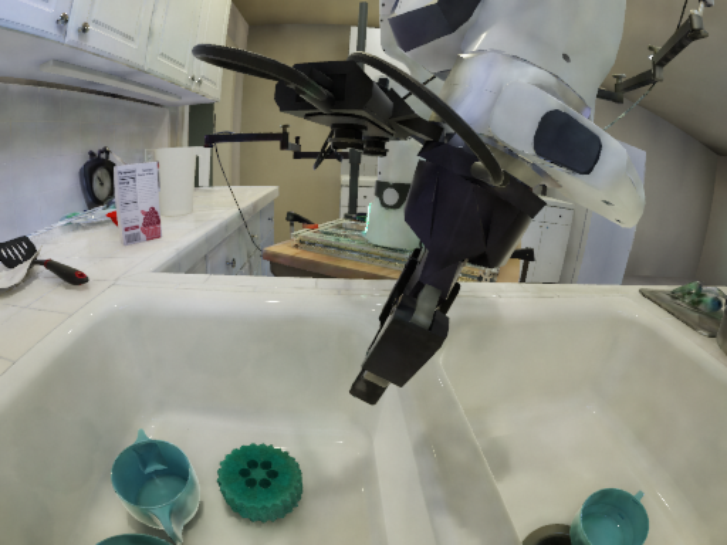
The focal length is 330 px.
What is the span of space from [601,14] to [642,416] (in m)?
0.532

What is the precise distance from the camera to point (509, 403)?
0.449 meters

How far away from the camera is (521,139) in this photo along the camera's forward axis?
12.2 cm

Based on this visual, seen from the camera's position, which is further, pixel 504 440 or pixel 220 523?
pixel 504 440

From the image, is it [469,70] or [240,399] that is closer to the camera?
[469,70]

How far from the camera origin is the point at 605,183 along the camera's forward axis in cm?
9.5

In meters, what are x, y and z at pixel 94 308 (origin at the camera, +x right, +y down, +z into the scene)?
(-0.334, 0.045, 0.308)

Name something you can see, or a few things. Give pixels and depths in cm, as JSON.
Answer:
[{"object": "white plastic jug", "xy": [172, 202], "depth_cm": 82.2}, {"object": "blue cup", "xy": [148, 464], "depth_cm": 29.1}, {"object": "sugar box", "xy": [134, 180], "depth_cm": 54.0}, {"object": "green scrubber", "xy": [259, 480], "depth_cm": 30.1}]

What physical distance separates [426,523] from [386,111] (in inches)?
9.96

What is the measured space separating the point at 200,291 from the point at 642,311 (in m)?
0.666

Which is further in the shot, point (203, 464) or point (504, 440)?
point (504, 440)

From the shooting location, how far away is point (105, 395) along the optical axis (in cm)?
30.0

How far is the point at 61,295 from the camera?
0.325 meters

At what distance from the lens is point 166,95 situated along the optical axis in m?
1.066

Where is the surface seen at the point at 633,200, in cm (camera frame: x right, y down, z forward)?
(11.4, -3.0, 10.2)

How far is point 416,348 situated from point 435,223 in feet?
0.207

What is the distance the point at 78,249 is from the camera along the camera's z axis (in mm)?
524

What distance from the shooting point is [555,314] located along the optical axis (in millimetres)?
407
